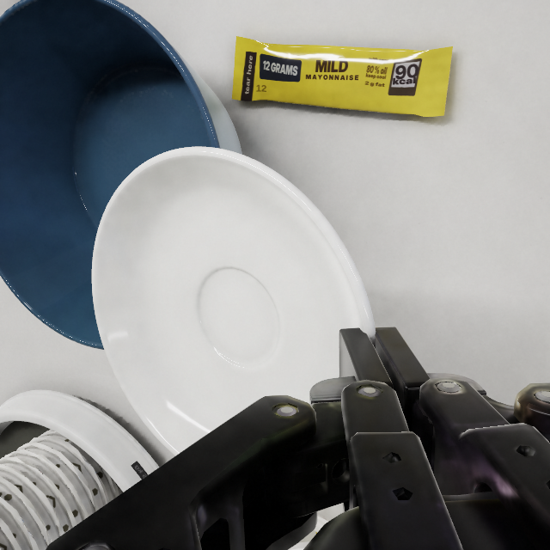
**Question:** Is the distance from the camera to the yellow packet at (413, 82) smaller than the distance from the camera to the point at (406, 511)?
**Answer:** No

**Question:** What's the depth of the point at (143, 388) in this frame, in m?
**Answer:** Estimated at 0.233 m.

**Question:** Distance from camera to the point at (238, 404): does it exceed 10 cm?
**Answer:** Yes

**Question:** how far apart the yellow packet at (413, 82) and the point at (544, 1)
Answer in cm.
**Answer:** Roughly 5.8 cm.

